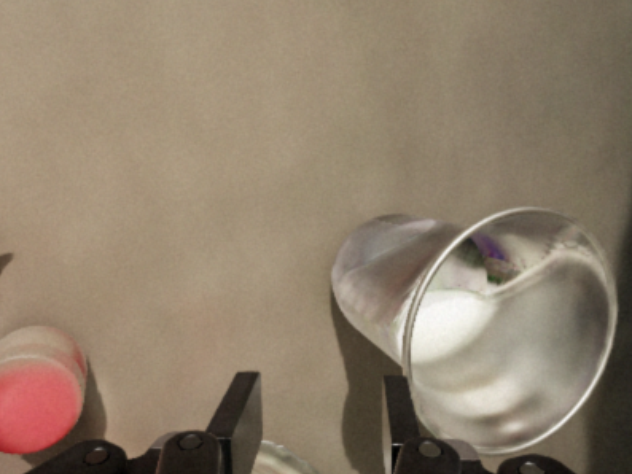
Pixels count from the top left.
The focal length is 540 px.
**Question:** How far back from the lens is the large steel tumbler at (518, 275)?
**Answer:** Roughly 30.3 centimetres.

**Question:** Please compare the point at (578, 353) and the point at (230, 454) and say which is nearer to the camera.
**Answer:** The point at (230, 454).

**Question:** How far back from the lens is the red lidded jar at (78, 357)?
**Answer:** Roughly 28.9 centimetres.

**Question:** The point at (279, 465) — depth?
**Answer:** Roughly 34.6 centimetres.

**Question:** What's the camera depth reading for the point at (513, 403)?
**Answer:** Roughly 27.7 centimetres.

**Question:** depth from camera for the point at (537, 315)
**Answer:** Roughly 29.5 centimetres.

